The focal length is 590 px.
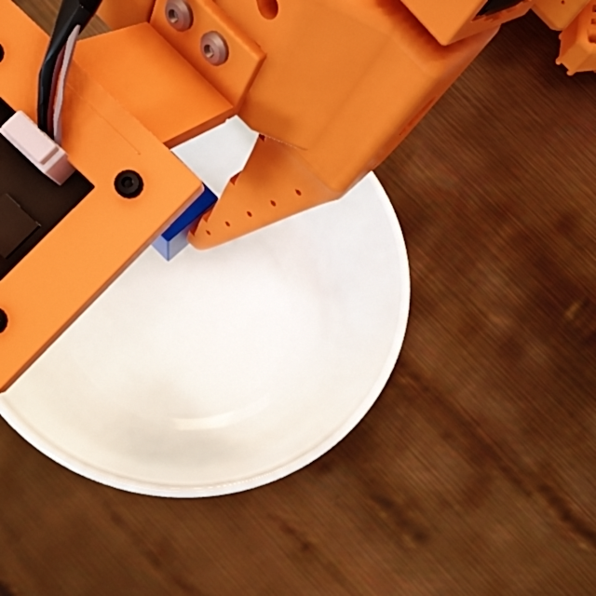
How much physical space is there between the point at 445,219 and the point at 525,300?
5.0 cm

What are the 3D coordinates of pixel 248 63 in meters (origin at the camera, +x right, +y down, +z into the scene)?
(-0.008, -0.038, 0.095)

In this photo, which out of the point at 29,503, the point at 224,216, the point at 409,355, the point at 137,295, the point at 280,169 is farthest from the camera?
the point at 409,355

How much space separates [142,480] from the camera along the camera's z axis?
6.18 inches

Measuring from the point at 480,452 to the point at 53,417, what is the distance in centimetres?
16.0

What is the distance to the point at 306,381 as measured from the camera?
0.708 feet

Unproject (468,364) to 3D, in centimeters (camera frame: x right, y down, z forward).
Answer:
(7.1, 2.8, 24.7)

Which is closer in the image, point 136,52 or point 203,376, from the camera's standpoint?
point 136,52

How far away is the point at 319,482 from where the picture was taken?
8.61 inches

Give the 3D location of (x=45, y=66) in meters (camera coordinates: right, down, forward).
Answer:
(-0.033, -0.030, 0.077)

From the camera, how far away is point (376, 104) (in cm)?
9.9

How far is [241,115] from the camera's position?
10.8 cm

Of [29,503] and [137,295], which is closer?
[29,503]

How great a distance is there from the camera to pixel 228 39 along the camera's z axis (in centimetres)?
9.5

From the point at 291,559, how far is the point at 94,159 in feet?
0.56

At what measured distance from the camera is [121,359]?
8.27 inches

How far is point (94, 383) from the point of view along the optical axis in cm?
20.3

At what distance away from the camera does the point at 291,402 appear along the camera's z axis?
0.21 metres

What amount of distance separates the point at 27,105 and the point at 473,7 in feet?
0.21

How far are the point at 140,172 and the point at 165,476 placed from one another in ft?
0.37

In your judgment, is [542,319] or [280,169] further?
[542,319]

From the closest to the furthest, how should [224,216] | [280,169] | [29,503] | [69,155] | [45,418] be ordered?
[69,155]
[280,169]
[224,216]
[45,418]
[29,503]

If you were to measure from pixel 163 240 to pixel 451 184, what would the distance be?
0.16 metres
